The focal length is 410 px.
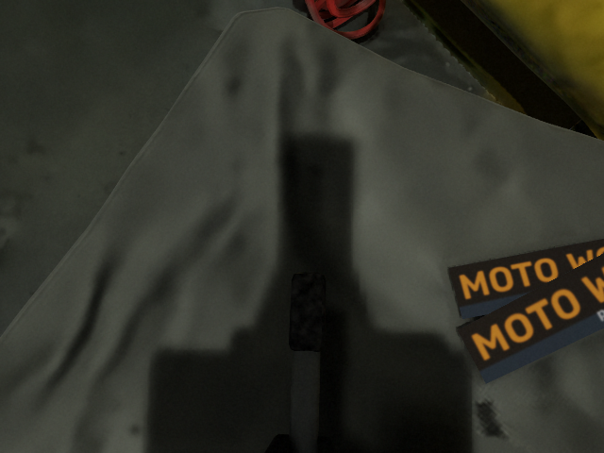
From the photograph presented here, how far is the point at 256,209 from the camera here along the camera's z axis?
0.491 ft

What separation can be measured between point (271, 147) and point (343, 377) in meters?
0.086

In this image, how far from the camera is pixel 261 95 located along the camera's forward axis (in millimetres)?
159

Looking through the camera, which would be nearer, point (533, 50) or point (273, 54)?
point (273, 54)

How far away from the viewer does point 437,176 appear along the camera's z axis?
153mm

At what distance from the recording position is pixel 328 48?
0.163 meters

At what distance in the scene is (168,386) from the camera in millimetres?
136

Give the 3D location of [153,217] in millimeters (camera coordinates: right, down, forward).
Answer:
(-54, -3, 148)

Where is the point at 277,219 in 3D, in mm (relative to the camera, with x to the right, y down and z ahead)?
(-9, -3, 149)

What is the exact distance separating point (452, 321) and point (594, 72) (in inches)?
12.95

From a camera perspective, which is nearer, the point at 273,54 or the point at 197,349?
the point at 197,349

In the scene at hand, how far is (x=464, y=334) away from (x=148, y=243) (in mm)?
115

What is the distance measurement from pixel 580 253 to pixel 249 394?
0.415ft

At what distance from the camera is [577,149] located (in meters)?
0.156

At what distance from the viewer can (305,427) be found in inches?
3.79

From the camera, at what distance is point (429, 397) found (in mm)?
138

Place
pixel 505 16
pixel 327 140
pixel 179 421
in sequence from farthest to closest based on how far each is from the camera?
pixel 505 16, pixel 327 140, pixel 179 421

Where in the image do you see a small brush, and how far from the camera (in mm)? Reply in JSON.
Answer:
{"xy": [305, 286], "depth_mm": 104}
